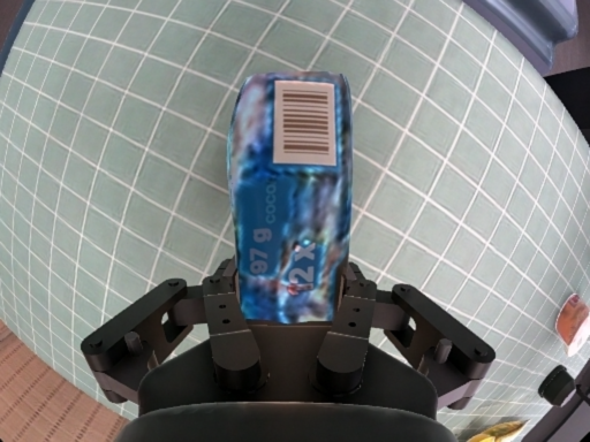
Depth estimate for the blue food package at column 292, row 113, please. 10.5 centimetres
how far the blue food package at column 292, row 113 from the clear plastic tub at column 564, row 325 49.0 centimetres
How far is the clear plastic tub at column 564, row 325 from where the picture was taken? 23.3 centimetres
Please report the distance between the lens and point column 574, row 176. 20.7 centimetres
